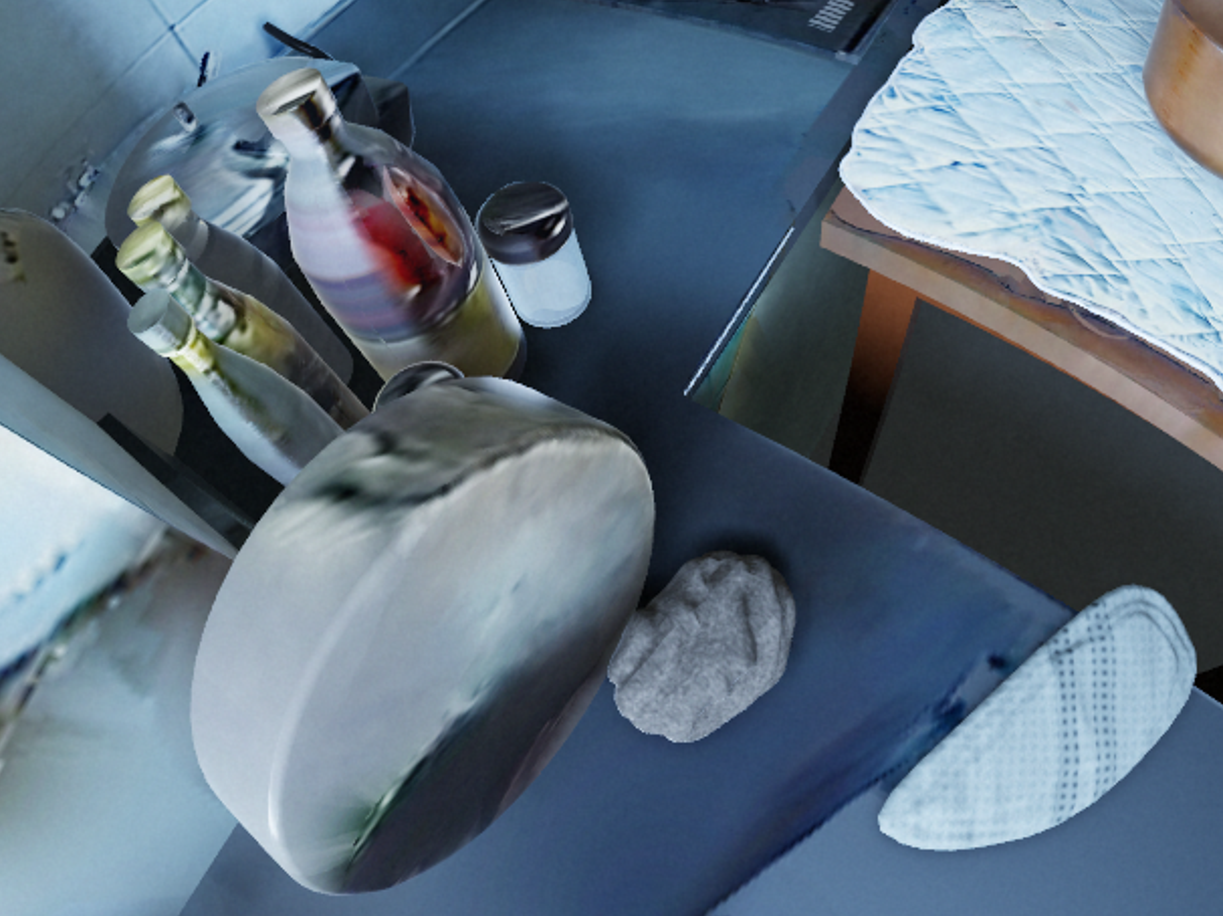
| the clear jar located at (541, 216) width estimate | 0.065 m. |
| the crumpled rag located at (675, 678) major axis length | 0.132 m. |
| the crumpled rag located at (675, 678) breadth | 0.092 m. |
